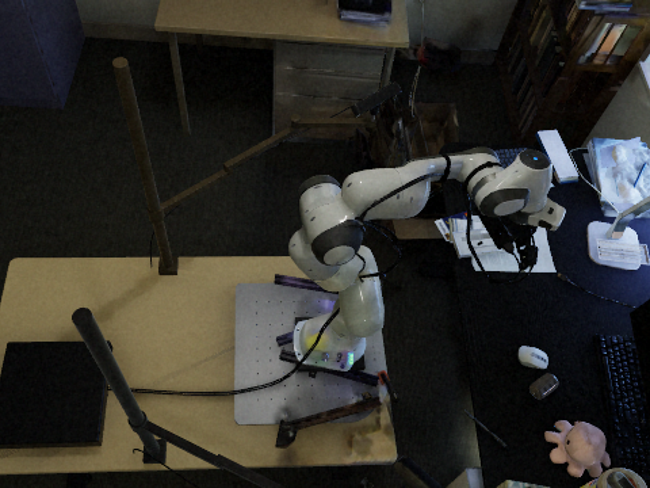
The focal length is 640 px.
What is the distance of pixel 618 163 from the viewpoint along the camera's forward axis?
8.056ft

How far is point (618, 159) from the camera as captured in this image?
245.7cm

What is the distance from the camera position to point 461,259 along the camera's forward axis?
223.5cm

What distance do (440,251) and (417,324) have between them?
419 millimetres

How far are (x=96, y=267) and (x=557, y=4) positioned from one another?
2430mm

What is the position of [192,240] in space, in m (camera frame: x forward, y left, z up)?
(3.012, 0.627, 0.016)

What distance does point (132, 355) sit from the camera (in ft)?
6.292

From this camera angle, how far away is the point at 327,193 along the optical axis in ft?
4.566

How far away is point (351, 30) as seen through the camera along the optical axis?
109.81 inches

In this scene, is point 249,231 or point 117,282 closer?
point 117,282

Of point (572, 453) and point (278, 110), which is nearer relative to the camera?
point (572, 453)

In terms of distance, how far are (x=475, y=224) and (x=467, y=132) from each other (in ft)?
4.528

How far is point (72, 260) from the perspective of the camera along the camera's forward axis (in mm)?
2068

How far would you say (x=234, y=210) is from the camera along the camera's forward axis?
3127 mm

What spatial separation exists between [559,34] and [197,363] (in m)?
2.219

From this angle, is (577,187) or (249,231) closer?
(577,187)

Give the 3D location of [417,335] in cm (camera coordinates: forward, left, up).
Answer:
(286.9, -41.0, -40.6)

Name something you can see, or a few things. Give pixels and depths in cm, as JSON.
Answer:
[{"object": "white mouse", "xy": [524, 357], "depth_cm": 203.3}]
